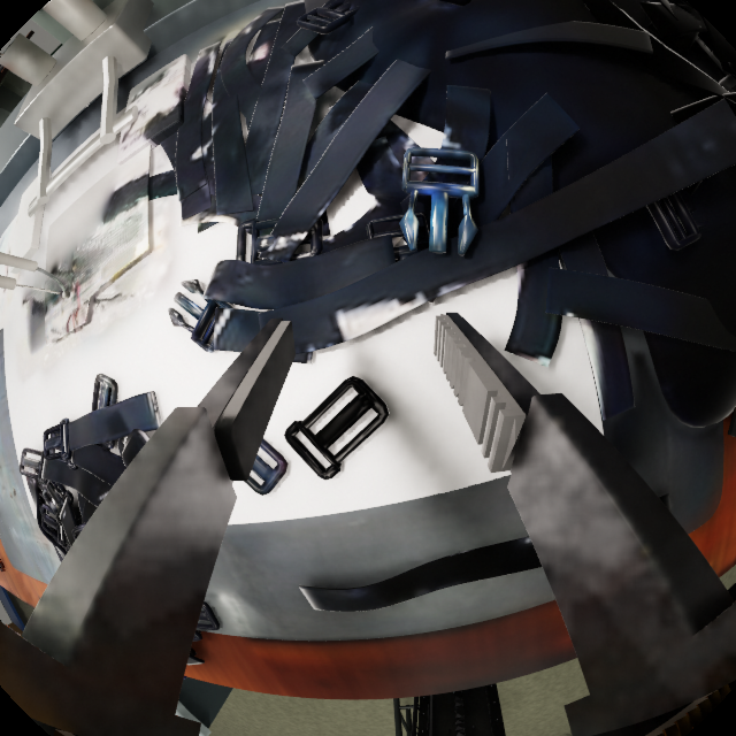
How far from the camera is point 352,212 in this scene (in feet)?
0.467

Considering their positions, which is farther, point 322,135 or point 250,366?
point 322,135

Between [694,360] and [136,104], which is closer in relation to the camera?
[694,360]

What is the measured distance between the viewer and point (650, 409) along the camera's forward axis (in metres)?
0.122

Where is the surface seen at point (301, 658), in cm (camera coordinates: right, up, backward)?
(-4.2, -18.4, -15.4)

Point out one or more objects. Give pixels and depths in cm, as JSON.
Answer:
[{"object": "black plastic buckle", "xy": [328, 431], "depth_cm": 13.8}, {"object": "pronged buckle", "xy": [465, 237], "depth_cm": 11.6}, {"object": "dark strap", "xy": [289, 291], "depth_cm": 14.1}, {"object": "sewing machine", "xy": [158, 101], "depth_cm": 15.3}]

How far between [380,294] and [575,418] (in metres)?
0.100

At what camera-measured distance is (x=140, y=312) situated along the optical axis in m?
0.160

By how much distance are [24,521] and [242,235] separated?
39.0 cm

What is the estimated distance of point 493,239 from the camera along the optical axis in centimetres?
12.0

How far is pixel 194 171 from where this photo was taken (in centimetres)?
15.1

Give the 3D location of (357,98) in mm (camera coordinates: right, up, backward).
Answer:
(-6, 139, -134)

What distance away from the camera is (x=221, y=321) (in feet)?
0.460

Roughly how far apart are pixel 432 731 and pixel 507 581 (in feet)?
1.776

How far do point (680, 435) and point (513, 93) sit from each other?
184 millimetres

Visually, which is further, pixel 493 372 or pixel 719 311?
pixel 719 311

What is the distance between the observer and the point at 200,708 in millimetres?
501

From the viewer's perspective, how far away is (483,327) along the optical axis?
13.4cm
